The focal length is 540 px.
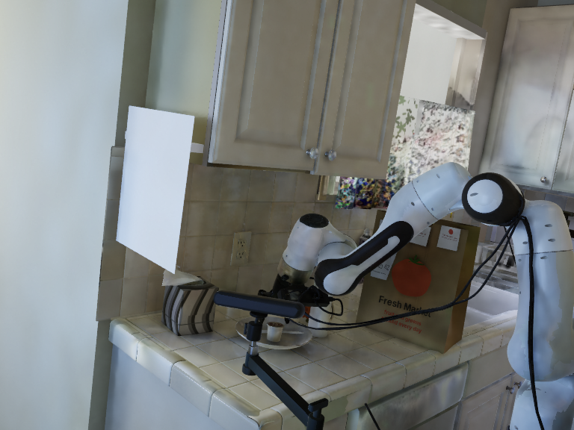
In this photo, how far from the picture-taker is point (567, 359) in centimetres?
100.7

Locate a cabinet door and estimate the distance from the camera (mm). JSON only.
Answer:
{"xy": [363, 48], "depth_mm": 1527}

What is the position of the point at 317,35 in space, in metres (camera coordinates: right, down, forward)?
(0.078, -0.465, 1.395)

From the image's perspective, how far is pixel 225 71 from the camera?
120.9 cm

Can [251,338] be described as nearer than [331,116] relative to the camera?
Yes

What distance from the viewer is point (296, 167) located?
1.44 m

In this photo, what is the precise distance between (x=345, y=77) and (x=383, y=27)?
208 mm

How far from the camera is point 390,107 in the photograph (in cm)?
167.6

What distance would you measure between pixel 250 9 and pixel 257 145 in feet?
1.03

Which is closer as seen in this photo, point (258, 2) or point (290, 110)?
point (258, 2)

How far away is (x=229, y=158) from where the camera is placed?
126.5 cm

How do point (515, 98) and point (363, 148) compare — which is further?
point (515, 98)

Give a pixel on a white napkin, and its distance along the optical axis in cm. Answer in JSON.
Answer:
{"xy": [176, 279], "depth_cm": 144.4}

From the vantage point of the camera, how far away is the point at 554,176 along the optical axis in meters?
2.66

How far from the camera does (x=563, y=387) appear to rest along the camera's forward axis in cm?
108.8

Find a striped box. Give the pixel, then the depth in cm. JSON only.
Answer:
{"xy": [185, 300], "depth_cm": 143.3}

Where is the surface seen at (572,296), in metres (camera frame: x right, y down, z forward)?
(0.555, 0.159, 1.052)

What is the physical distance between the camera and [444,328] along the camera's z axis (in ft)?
5.21

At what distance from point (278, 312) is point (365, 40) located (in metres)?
0.90

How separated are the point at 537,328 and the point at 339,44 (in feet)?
2.84
